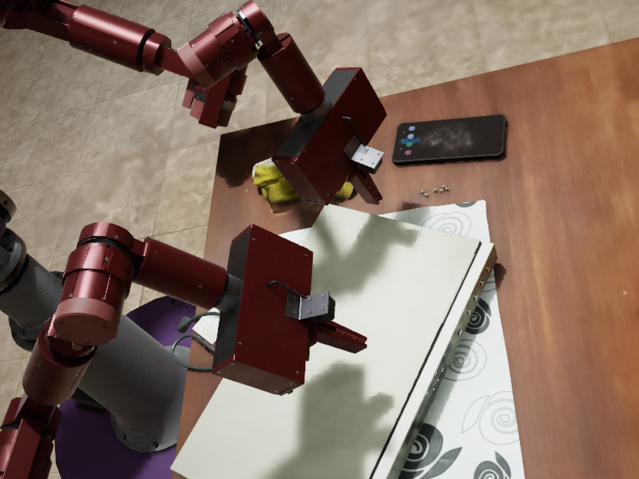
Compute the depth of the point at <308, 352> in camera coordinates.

73.4 centimetres

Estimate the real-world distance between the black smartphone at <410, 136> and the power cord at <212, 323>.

42.3 centimetres

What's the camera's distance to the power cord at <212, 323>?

104.1 centimetres

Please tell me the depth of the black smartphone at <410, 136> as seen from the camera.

111.8 centimetres

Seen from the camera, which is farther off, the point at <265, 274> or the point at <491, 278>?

the point at <491, 278>

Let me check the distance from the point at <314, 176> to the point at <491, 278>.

27.8 centimetres

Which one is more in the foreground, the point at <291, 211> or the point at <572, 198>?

the point at <572, 198>

